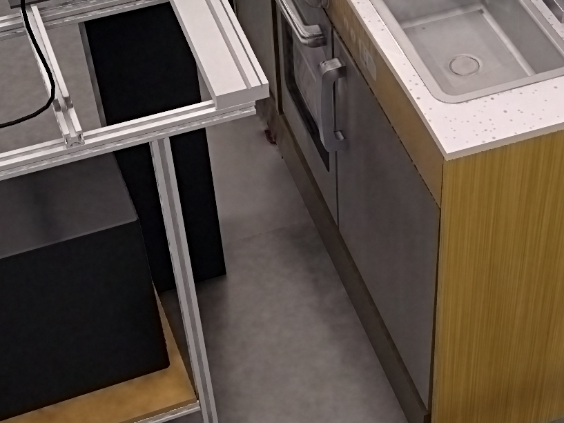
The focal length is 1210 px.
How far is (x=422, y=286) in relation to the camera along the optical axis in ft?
5.084

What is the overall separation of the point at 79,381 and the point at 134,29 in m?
0.480

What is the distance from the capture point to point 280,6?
1.758 metres

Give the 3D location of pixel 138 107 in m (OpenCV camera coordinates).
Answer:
(-0.204, -0.148, 1.728)

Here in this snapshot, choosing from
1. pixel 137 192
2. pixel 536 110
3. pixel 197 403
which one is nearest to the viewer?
pixel 536 110

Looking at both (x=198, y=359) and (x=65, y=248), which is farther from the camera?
(x=198, y=359)

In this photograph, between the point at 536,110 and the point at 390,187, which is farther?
the point at 390,187

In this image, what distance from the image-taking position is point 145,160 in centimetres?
180.1

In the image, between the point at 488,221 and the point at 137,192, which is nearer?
the point at 488,221

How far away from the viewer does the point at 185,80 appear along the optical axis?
172.0 centimetres

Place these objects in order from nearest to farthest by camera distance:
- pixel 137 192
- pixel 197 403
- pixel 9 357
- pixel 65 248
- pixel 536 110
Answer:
pixel 536 110 → pixel 65 248 → pixel 9 357 → pixel 197 403 → pixel 137 192

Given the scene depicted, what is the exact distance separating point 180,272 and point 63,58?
1109 mm

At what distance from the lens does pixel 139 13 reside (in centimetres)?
161.8

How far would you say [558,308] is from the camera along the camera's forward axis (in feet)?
5.222

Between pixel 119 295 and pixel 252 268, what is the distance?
51.0cm

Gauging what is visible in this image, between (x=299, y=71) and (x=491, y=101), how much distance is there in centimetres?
67.7

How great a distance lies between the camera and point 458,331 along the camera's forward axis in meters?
1.556

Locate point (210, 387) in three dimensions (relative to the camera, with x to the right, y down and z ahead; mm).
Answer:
(-97, 239, 1649)

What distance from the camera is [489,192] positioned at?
1384 millimetres

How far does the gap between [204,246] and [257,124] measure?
0.398 meters

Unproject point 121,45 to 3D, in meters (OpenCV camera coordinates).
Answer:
(-0.217, -0.226, 1.645)

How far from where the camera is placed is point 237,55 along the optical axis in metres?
1.349

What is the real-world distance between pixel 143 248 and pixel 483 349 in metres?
0.471
